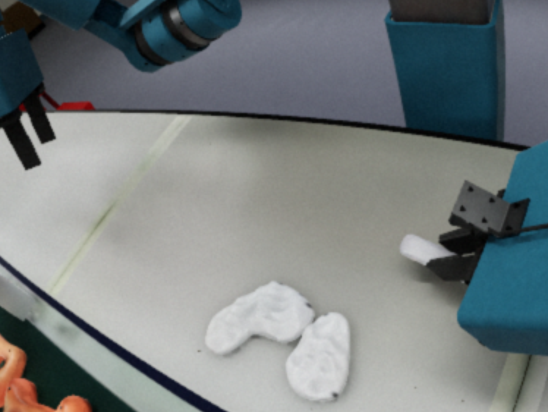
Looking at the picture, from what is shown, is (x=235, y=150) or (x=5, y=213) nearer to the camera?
(x=235, y=150)

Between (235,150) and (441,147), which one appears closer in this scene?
(441,147)

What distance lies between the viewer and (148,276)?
49.4 cm

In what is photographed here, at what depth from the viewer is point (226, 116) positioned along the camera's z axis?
658mm

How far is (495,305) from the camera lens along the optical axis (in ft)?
0.670

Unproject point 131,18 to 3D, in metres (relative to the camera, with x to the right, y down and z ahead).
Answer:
(-0.167, -0.224, 0.447)

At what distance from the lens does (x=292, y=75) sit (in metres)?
2.084

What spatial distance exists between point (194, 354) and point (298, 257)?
5.79 inches

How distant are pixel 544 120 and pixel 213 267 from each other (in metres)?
1.456

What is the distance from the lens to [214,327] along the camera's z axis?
15.83 inches

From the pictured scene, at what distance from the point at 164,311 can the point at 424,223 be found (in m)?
0.296

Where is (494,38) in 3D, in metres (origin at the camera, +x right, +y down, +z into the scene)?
(0.261, -0.199, 0.426)

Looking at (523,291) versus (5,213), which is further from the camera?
(5,213)

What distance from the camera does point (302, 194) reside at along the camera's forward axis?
493mm

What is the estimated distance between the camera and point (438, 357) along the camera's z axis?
32.0 cm

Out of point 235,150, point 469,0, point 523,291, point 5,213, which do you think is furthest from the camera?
point 5,213

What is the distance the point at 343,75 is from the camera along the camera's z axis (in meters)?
1.933

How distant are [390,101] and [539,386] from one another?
1565 millimetres

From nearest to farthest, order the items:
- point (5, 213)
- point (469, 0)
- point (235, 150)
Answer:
point (469, 0) < point (235, 150) < point (5, 213)

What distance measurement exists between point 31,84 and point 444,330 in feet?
1.798

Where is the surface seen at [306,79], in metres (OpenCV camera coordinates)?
(0.164, -0.620, 2.011)

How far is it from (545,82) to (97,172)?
1.702 m

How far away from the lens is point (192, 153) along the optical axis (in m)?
0.626
